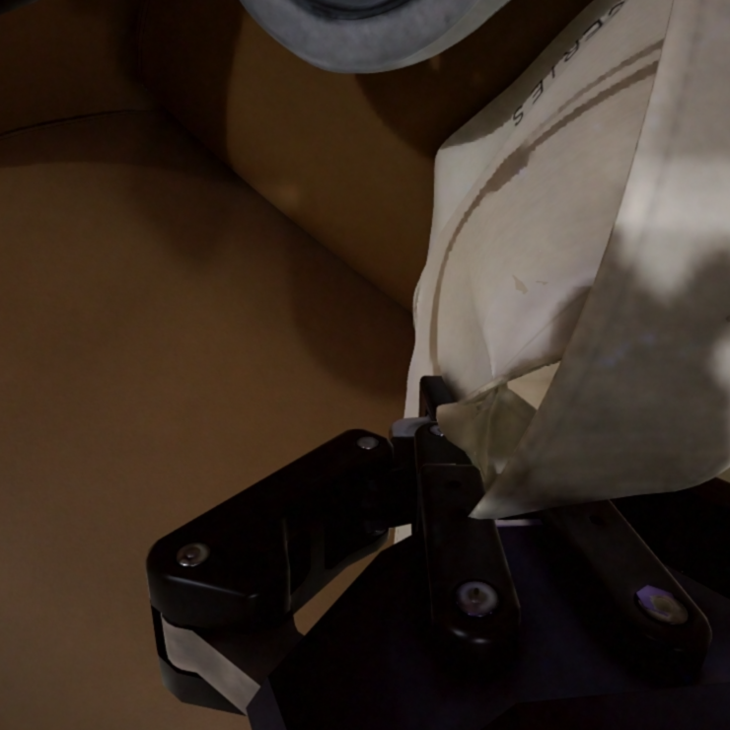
The estimated depth of point <395, 594> from the camera is 0.081 m.
Of point <458, 546> and point <552, 163>, the more remote from the camera is point <552, 163>.
The scene depth at point <474, 28> is 0.250 m.
The camera's distance to point <544, 297> comes out to 0.094 m.
The depth of point <601, 660> is 0.070 m.
As the crow flies, point <544, 297> to point <474, 28> is 0.217 m.
The real-world distance between point <601, 660> and point <395, 594> is approximately 0.029 m.
The distance between the lens and point <556, 515> is 0.091 m.
